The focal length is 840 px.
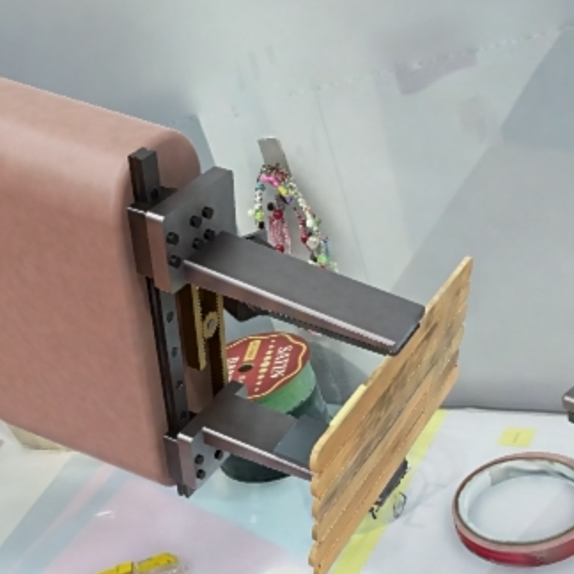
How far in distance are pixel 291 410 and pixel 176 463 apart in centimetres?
22.8

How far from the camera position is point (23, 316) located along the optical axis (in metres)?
0.31

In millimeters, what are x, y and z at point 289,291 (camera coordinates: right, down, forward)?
(1, 2, 258)

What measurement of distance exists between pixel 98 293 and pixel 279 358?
0.29 m

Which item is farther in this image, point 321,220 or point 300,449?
point 321,220

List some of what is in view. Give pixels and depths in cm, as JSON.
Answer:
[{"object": "bead bracelets", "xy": [291, 185], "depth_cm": 52.6}, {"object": "popsicle stick panel", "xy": [418, 371], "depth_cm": 27.3}, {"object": "red tape roll", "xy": [541, 555], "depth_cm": 41.8}]

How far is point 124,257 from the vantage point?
267 mm

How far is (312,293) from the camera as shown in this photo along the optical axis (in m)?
0.26

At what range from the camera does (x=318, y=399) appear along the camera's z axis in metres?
0.57

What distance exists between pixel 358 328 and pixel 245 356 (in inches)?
13.41

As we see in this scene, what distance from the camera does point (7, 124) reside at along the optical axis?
0.908 ft

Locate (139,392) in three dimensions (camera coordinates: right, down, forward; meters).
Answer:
(-0.052, 0.037, 0.298)

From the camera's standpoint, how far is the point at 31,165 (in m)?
0.27

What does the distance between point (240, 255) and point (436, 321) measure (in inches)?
2.65

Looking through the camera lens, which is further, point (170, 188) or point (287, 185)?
point (287, 185)

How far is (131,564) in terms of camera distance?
510 mm

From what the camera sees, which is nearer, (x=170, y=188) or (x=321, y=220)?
(x=170, y=188)

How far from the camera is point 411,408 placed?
0.28m
